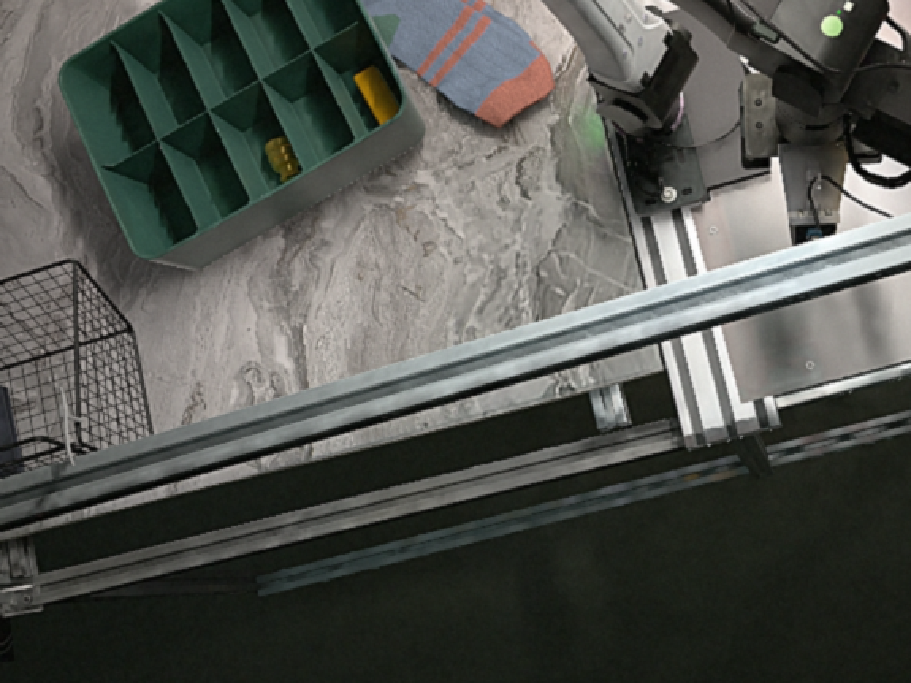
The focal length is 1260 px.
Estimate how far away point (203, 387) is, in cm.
125.4
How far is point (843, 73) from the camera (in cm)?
78.9
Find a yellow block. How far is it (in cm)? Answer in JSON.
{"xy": [388, 103], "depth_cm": 123.5}
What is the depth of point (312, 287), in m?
1.250
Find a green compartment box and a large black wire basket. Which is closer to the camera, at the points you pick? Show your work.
Green compartment box: pixel (221, 43), depth: about 130.2 cm
Large black wire basket: pixel (76, 328), depth: about 87.7 cm
Comparison: 87.7 < 130.2
Closer to the camera: large black wire basket
